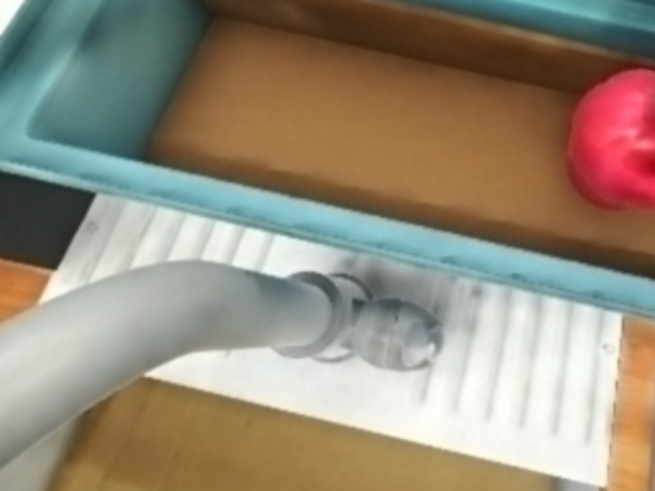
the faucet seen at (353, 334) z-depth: 23.5cm
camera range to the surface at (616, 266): 15.2cm
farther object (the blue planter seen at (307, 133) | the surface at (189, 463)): the surface at (189, 463)
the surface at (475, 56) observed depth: 16.3cm
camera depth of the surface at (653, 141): 10.9cm
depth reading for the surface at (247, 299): 13.3cm
